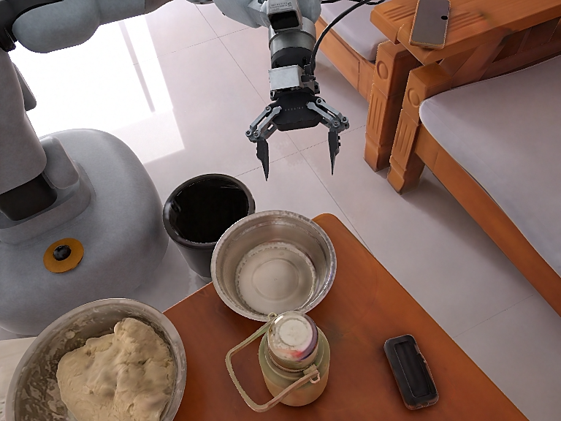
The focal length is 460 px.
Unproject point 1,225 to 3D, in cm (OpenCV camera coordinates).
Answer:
(-66.0, 3.5, 109.2)

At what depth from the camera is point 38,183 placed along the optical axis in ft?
3.351

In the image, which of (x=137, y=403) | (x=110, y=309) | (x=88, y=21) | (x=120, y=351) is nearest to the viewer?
(x=137, y=403)

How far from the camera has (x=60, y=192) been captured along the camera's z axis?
1140mm

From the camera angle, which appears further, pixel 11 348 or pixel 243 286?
pixel 11 348

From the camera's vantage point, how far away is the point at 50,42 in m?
0.814

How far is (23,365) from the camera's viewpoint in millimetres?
711

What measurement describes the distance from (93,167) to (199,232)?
0.343 m

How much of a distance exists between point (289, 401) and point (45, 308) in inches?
28.43

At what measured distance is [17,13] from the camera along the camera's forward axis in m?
0.782

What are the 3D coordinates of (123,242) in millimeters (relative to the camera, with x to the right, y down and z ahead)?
(-396, 80, 1161)

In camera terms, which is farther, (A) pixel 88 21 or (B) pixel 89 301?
(B) pixel 89 301

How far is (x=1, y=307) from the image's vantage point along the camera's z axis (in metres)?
1.090

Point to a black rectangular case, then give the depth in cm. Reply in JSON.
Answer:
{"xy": [407, 355], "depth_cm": 74.7}

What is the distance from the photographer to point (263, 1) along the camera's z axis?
73.6cm

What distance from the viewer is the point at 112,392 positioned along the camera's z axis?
67.0cm

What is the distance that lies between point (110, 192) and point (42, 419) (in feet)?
2.118

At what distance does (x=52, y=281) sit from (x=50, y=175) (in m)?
0.260

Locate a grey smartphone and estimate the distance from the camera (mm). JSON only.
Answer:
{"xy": [429, 14], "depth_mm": 1090}

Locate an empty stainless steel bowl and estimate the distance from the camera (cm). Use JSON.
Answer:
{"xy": [280, 279], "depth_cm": 85.9}

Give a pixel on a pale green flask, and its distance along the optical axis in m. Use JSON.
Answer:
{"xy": [292, 387], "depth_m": 0.612}
